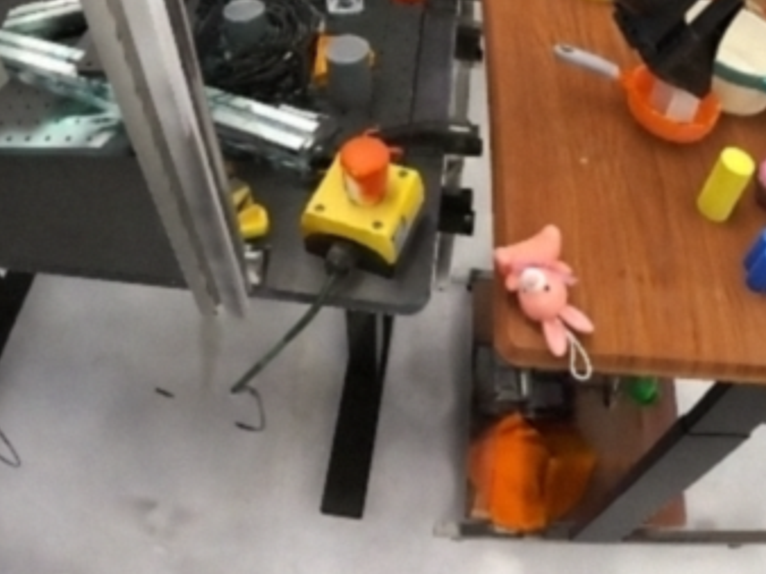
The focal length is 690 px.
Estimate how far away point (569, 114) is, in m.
0.584
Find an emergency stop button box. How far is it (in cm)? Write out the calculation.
Pixel: (363, 209)
Edge pixels: (319, 187), (410, 240)
Size in the image = √((410 − 319)² + (240 − 187)²) = 105 px
Real size ≈ 8.6 cm
Depth = focal length × real size ÷ size in the image = 690 × 8.6 ÷ 105 = 56.5 cm
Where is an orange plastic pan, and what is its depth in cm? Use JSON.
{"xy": [708, 110], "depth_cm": 56.6}
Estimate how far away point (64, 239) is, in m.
0.606
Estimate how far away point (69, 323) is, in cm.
139.7
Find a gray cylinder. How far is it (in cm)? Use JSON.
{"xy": [347, 96], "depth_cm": 63.1}
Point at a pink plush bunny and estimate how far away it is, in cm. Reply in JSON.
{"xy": [533, 273], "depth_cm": 45.4}
